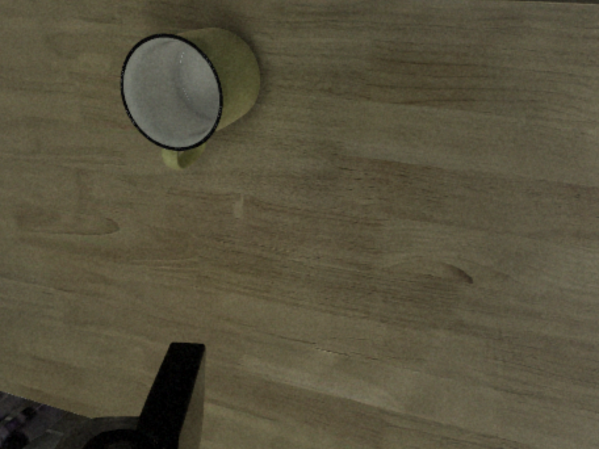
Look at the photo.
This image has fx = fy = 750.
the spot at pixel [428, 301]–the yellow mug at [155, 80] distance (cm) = 31.2
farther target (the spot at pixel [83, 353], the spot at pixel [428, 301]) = spot at pixel [83, 353]
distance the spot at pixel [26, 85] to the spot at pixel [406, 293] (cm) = 44.1
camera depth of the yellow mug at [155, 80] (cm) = 65.1
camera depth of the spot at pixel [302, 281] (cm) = 72.2
